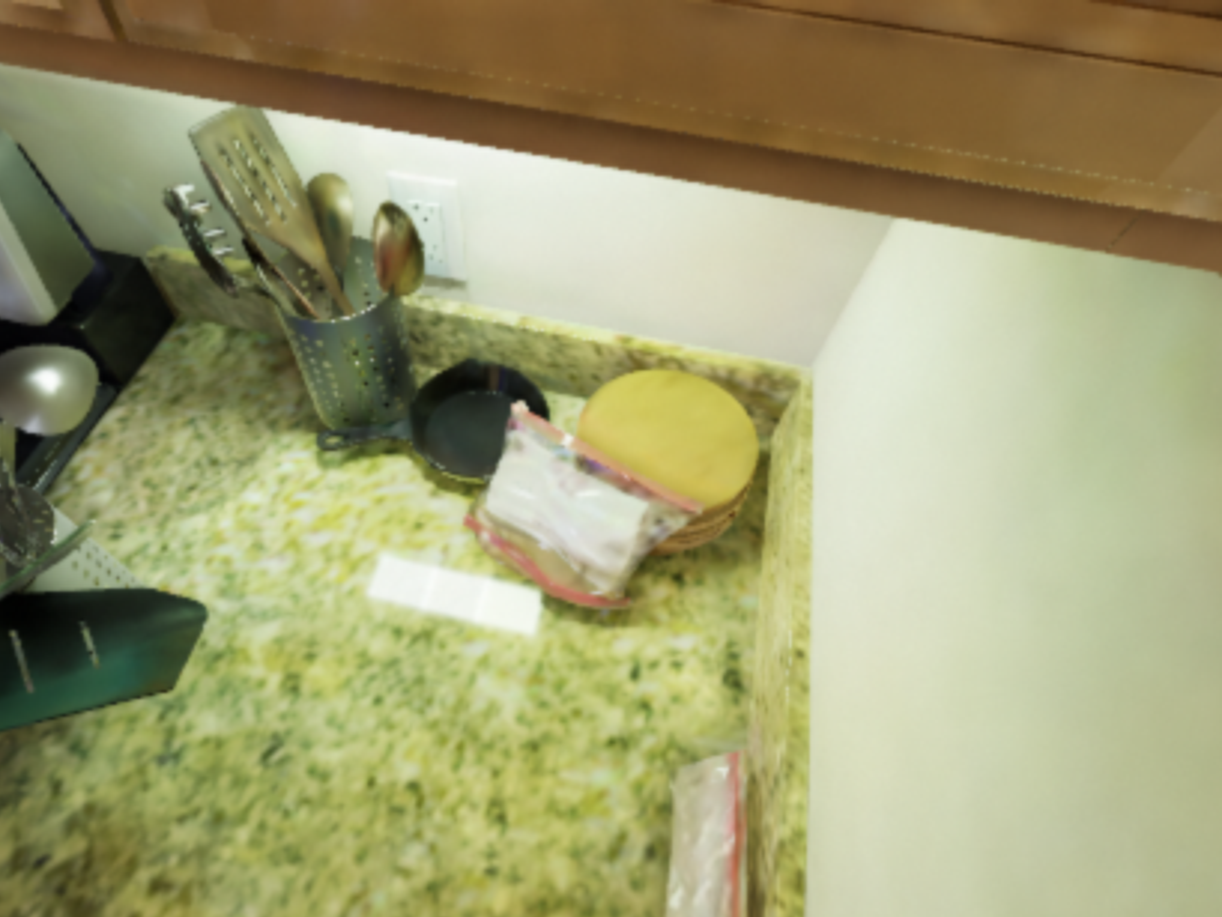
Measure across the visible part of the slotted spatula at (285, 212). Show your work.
Real span ≈ 6.0 cm
Edge pixels: (254, 231), (307, 200)
Apparent span = √((307 - 254)² + (231 - 200)²) = 61 px
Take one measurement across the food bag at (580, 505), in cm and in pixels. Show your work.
Real span ≈ 14.0 cm
Edge pixels: (536, 584), (608, 457)
Apparent span = √((608 - 536)² + (584 - 457)²) = 146 px
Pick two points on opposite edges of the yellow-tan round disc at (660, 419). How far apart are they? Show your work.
Real span ≈ 17.4 cm
Edge pixels: (606, 385), (749, 476)
Apparent span = √((749 - 606)² + (476 - 385)²) = 169 px
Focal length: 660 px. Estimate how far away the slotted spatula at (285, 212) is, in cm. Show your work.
Depth = focal length · real span / apparent span = 660 · 6.0 / 61 = 64.9 cm
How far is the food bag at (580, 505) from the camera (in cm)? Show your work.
Depth = focal length · real span / apparent span = 660 · 14.0 / 146 = 63.3 cm
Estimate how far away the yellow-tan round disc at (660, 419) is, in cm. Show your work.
Depth = focal length · real span / apparent span = 660 · 17.4 / 169 = 68.0 cm
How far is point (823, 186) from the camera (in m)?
0.226
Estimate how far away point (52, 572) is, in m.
0.474
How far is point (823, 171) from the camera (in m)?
0.222
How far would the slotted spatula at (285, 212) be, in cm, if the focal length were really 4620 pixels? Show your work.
Depth = focal length · real span / apparent span = 4620 · 6.0 / 61 = 454.4 cm
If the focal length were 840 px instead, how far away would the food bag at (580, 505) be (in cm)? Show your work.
Depth = focal length · real span / apparent span = 840 · 14.0 / 146 = 80.5 cm
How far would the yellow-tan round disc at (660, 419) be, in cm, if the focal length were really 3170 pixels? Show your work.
Depth = focal length · real span / apparent span = 3170 · 17.4 / 169 = 326.4 cm
